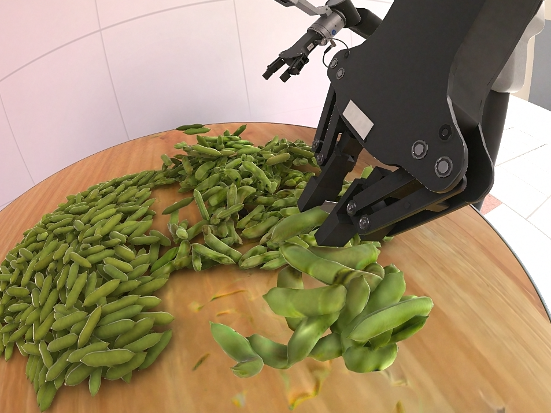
### Not the pixel distance, the real one: how far is the spot at <5, 211> from the spot at <439, 184> in cm? Number only.
92.9

### Hey, which is nearer the camera, the spot at <356, 53> or the spot at <51, 399>?
spot at <356, 53>

### how far away is the spot at <383, 295> from the spot at <51, 399>
I need it in cm. Number only.
28.5

### I need to know: is the spot at <506, 388> over 5 centimeters from the camera? (yes/no)
Yes

